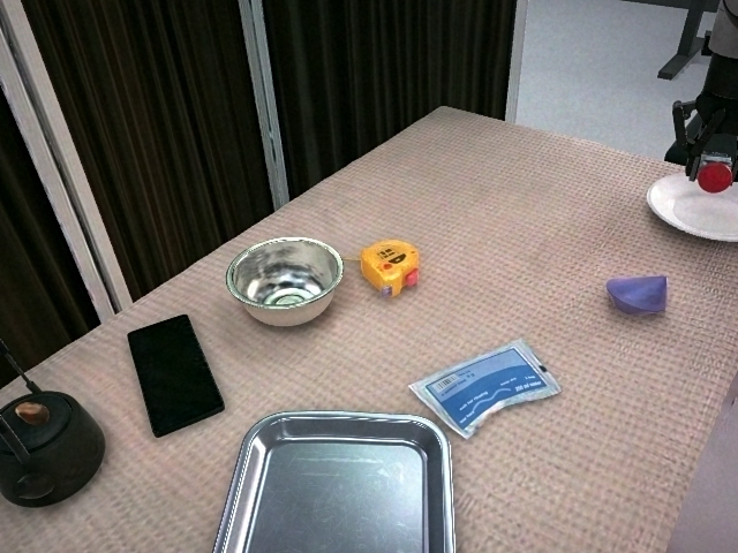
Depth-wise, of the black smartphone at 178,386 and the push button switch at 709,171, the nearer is the black smartphone.
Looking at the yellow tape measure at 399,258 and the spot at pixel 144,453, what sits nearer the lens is the spot at pixel 144,453.
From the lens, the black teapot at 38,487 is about 511mm away.
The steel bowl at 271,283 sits 770mm from the camera.
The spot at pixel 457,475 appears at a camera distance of 556mm.
